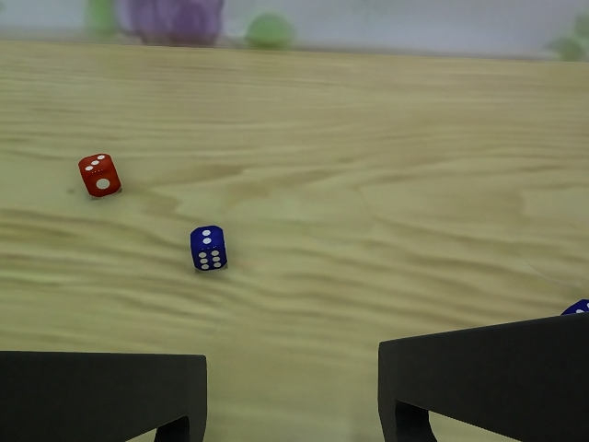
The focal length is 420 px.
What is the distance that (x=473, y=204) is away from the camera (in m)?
0.185

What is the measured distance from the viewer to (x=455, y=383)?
0.160 ft

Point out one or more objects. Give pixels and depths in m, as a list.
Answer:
- blue die [206, 248]: 0.150 m
- red die [99, 170]: 0.181 m

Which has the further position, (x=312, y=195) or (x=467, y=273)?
(x=312, y=195)

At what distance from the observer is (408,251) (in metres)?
0.165

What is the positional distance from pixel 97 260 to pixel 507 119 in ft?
0.725

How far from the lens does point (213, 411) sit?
0.121m

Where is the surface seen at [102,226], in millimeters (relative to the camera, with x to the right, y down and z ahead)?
(-79, 2, 175)

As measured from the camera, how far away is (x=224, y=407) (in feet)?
0.399

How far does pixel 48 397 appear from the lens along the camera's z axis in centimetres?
3.5

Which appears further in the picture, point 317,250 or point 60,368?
point 317,250

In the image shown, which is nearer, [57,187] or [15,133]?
[57,187]

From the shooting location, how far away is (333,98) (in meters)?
0.255

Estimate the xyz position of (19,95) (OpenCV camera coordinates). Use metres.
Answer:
(-0.167, -0.076, 0.258)

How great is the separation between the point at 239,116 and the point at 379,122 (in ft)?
0.257

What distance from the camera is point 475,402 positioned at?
4.4 cm

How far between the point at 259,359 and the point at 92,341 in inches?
2.15
